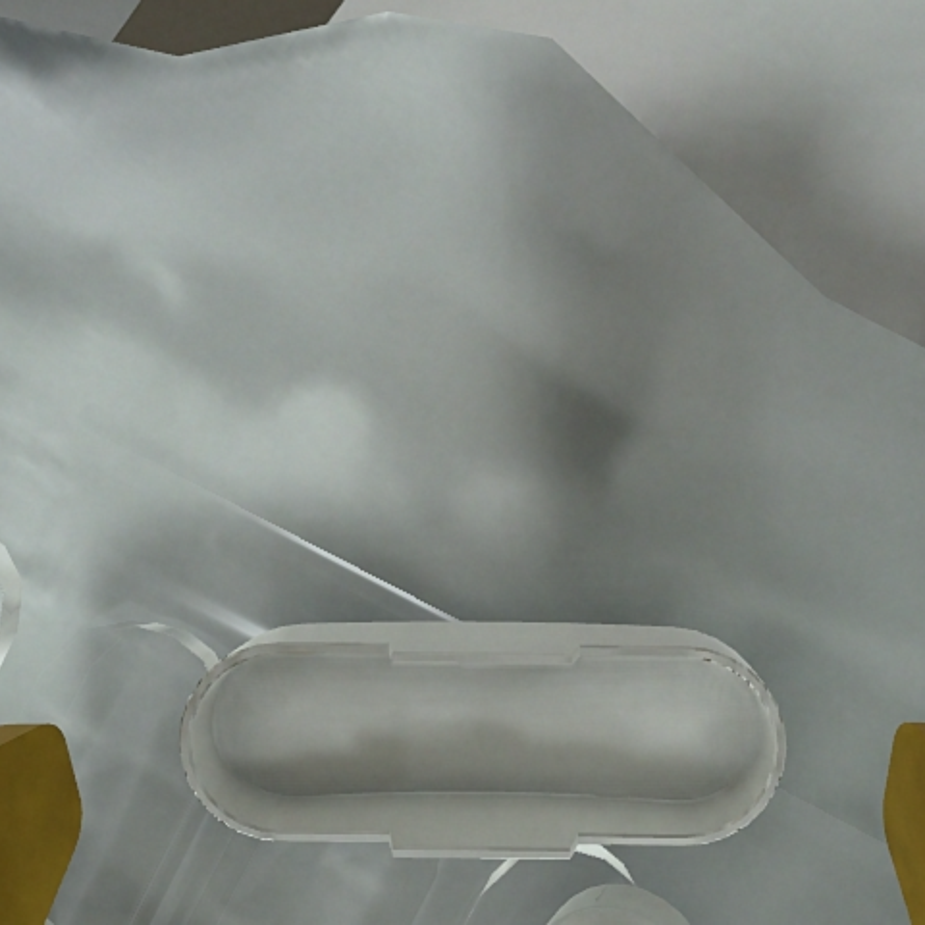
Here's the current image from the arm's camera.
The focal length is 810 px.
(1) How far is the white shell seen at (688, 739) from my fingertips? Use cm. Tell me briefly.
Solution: 2.8 cm, roughly.
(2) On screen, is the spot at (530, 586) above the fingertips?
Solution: Yes.
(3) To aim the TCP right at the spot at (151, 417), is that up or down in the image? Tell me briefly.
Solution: Up, in the camera frame.
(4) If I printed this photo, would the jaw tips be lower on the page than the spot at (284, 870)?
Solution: No.
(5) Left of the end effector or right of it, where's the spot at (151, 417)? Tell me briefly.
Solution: My answer: left.
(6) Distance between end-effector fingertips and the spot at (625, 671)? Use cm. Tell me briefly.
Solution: It's 2.3 cm.
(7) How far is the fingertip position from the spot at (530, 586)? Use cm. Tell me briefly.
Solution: I estimate 3.1 cm.
